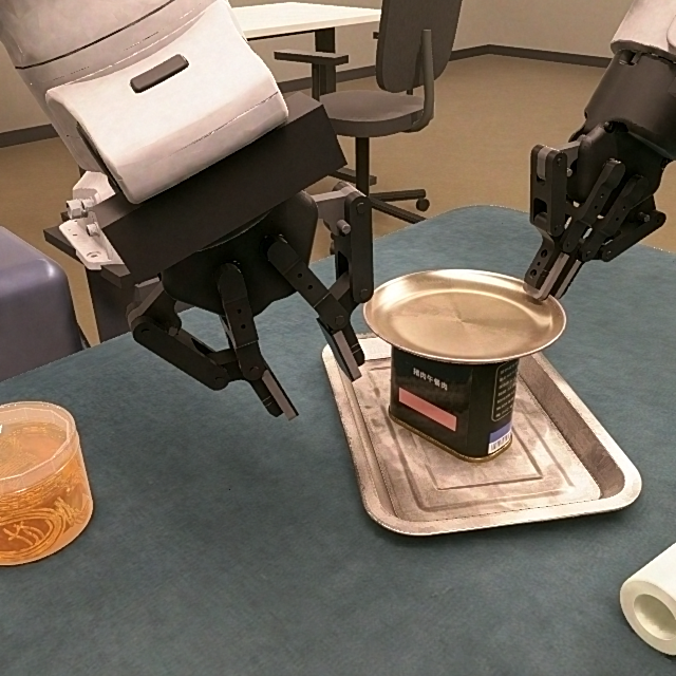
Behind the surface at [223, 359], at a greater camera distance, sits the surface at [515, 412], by 20 centimetres.
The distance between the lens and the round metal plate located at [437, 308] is 55 centimetres.
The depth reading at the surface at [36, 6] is 26 centimetres.
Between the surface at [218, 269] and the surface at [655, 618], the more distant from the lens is the surface at [655, 618].
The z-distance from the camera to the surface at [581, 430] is 55 centimetres.
